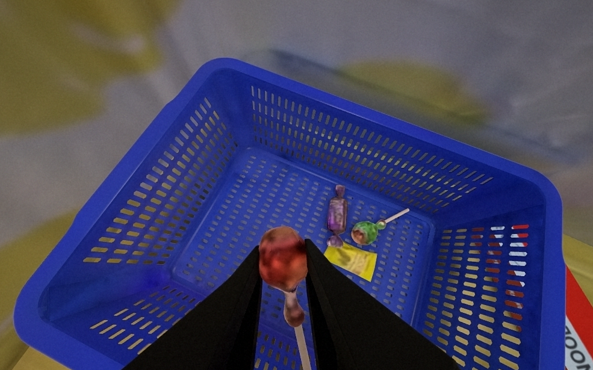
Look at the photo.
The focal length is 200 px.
- Which object lies further away from the lens, the yellow wrapped candy @ x=345, y=259 or the blue plastic basket @ x=86, y=292?
- Between the yellow wrapped candy @ x=345, y=259 and the blue plastic basket @ x=86, y=292, the one lying at greater depth is the yellow wrapped candy.
- Which object lies further away from the lens, the red lollipop @ x=286, y=265 or the green lollipop @ x=366, y=231?
- Between the red lollipop @ x=286, y=265 and the green lollipop @ x=366, y=231, the one lying at greater depth is the green lollipop.
- Which object lies further away from the lens, the spot at pixel x=143, y=220 or the purple wrapped candy @ x=338, y=218?
- Between the spot at pixel x=143, y=220 and the purple wrapped candy @ x=338, y=218, the one lying at greater depth is the purple wrapped candy @ x=338, y=218.
